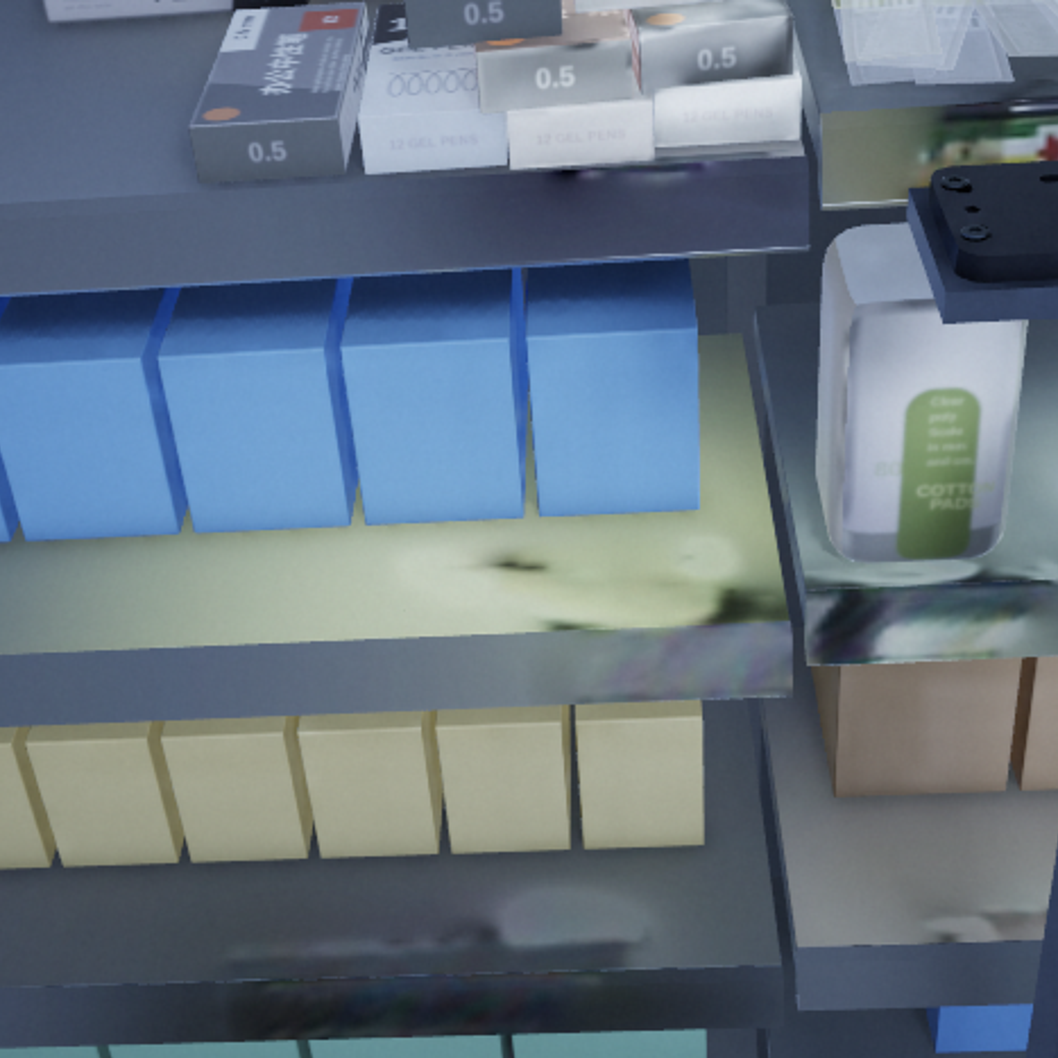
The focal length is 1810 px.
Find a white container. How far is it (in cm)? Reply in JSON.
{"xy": [929, 490], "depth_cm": 88.6}
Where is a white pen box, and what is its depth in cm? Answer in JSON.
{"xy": [572, 130], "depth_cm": 78.1}
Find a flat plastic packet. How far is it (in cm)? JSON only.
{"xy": [1041, 26], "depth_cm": 81.1}
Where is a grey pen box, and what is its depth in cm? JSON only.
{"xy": [302, 103], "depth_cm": 80.0}
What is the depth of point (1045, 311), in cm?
60.4
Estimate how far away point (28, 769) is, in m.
1.161
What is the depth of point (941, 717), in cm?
112.3
